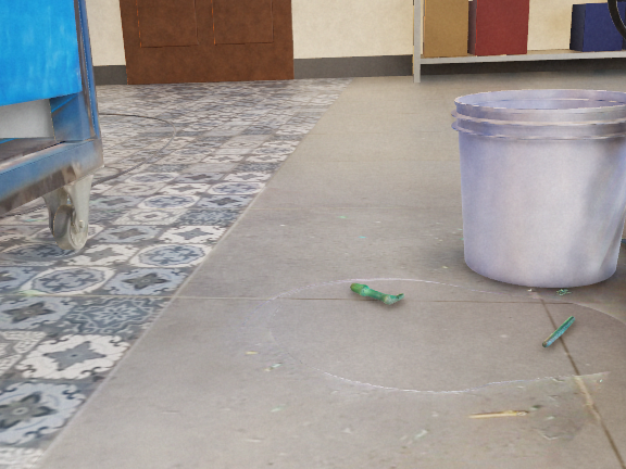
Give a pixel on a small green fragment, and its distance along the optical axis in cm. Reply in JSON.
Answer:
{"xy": [354, 287], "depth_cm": 78.6}

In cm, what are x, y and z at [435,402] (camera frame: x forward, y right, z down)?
(56.4, 9.7, 13.3)

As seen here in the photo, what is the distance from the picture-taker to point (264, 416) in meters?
0.550

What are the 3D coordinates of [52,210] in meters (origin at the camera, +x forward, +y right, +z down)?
(0.941, -0.350, -0.033)

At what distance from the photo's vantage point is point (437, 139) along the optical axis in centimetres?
177.7

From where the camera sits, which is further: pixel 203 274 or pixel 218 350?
pixel 203 274

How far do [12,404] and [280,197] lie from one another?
72.6cm

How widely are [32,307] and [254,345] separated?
0.925ft

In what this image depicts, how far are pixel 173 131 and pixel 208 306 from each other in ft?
4.595

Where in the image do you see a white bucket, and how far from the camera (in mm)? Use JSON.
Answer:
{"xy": [535, 170], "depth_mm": 748}

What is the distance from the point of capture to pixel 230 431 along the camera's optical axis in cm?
53.1

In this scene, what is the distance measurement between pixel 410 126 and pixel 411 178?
2.263ft

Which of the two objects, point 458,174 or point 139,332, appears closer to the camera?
point 139,332

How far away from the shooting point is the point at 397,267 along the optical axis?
872 mm

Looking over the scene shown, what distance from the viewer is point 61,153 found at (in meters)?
0.848

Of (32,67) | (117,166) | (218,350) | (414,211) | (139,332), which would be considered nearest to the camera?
(218,350)

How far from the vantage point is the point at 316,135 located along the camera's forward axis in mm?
1918

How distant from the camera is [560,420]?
1.750 feet

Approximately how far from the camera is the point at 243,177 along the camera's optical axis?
141.9 centimetres
